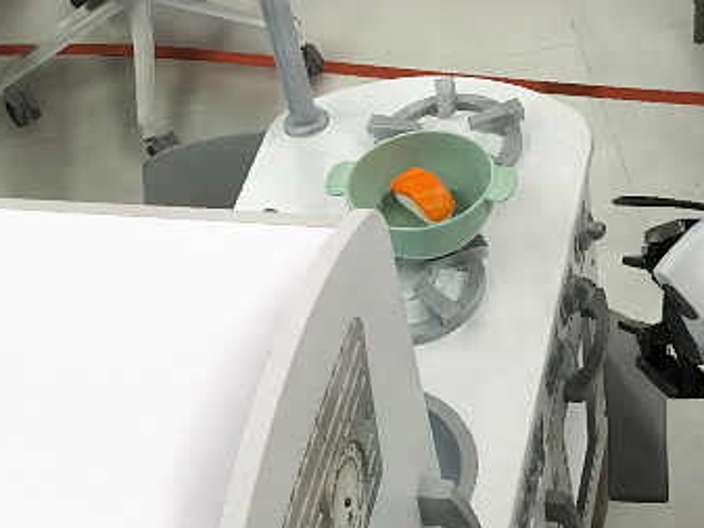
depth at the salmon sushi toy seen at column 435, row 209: 114.2 centimeters.
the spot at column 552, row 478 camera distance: 117.6 centimeters.
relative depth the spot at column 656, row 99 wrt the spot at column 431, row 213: 148.7 centimeters.
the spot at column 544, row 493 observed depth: 113.6 centimeters.
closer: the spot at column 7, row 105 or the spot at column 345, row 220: The spot at column 345, row 220.
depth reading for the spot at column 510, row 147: 124.5 centimeters.
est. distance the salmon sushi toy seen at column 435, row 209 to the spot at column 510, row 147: 13.8 centimeters.
